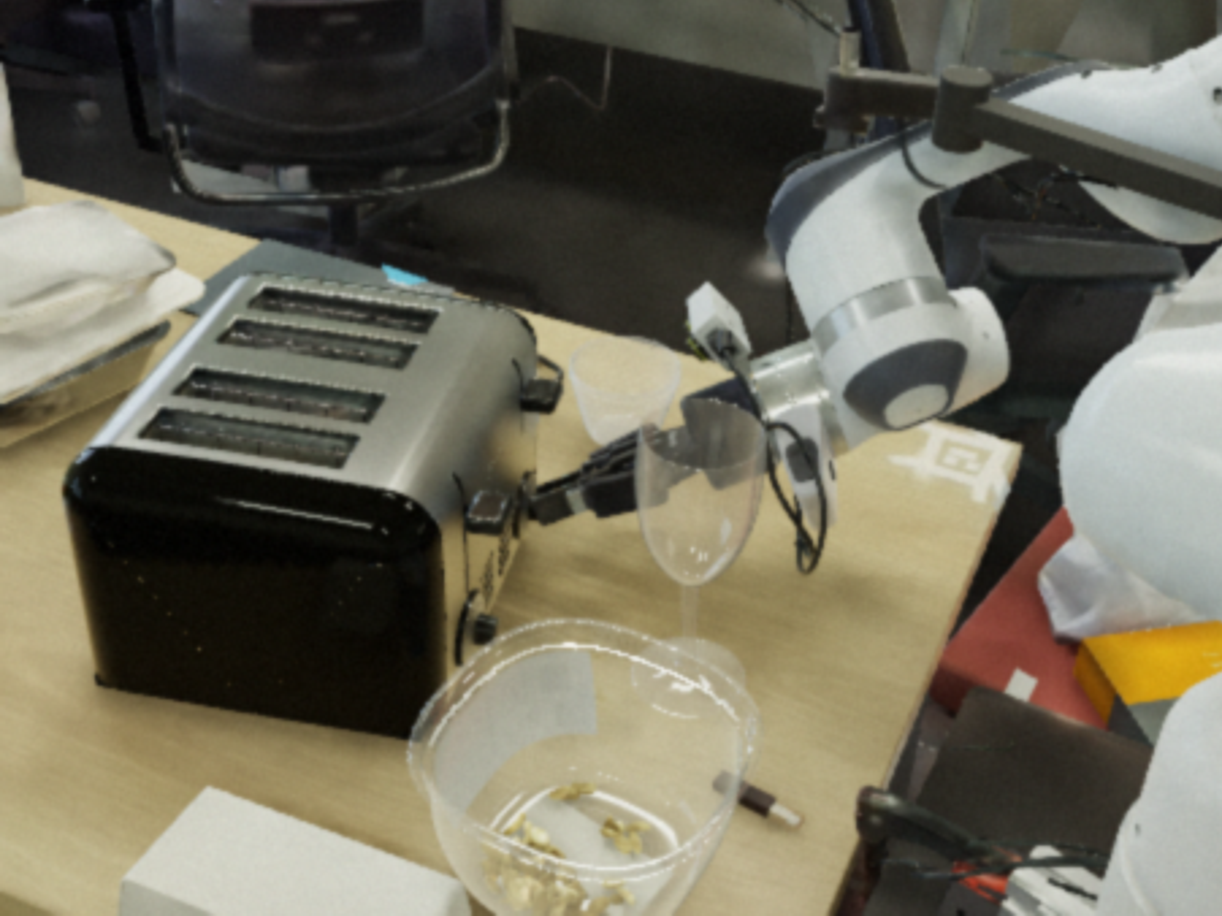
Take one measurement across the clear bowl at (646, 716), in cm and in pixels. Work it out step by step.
Physical span: about 18.4 cm
Edges: (429, 702), (717, 845)
Span in the image = sqrt((717 - 429)^2 + (845 - 702)^2) = 322 px
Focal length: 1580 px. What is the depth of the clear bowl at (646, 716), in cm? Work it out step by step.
Depth = focal length * physical span / span in the image = 1580 * 18.4 / 322 = 90.3 cm
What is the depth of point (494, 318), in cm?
112.6
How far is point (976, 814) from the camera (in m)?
1.023
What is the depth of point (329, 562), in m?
0.943
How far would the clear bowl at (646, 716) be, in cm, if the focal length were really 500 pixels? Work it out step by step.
Depth = focal length * physical span / span in the image = 500 * 18.4 / 322 = 28.6 cm
